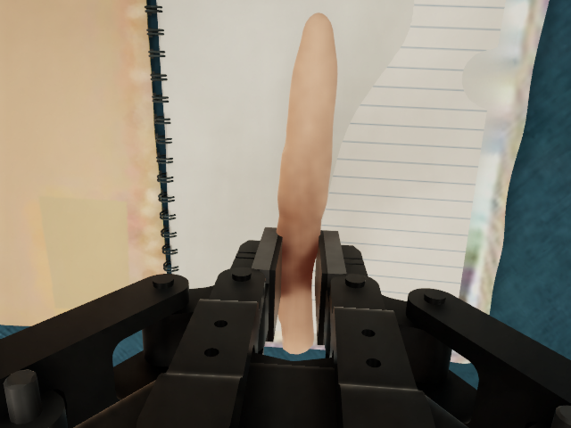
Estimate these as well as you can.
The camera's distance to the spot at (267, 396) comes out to 0.077 m.
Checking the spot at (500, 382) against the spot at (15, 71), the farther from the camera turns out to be the spot at (15, 71).
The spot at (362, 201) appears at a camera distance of 0.204 m.
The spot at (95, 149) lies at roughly 0.206 m from the camera.
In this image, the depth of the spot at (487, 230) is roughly 0.205 m.
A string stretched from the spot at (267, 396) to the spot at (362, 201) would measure 0.137 m.
